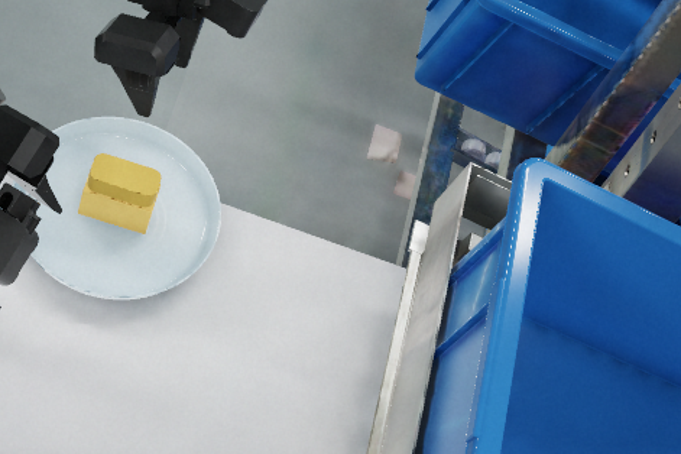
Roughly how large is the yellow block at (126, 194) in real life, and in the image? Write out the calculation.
True size ≈ 6.0 cm
Edge pixels: (86, 181), (154, 203)
Size in the image = sqrt((154 - 86)^2 + (203 - 181)^2) = 71 px
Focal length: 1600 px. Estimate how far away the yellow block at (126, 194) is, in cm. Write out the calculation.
Depth = focal length * true size / size in the image = 1600 * 6.0 / 71 = 135.2 cm
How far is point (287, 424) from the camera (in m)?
1.331
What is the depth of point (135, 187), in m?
1.349
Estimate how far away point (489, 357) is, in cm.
106.4
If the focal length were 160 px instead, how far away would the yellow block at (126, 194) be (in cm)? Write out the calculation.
Depth = focal length * true size / size in the image = 160 * 6.0 / 71 = 13.5 cm
